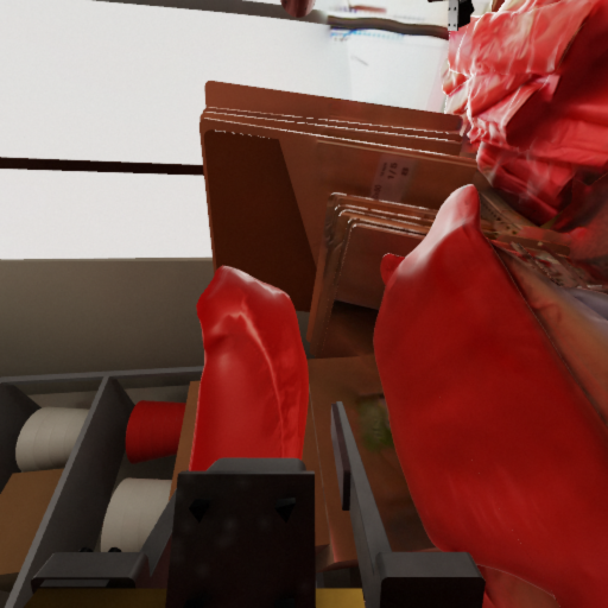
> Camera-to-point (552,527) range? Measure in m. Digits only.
0.252
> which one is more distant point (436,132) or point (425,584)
point (436,132)
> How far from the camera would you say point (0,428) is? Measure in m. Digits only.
1.368
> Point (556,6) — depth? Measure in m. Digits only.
0.532
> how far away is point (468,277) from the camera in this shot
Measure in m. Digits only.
0.345
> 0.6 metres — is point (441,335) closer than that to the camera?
Yes.
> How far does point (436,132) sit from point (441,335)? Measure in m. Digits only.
0.672
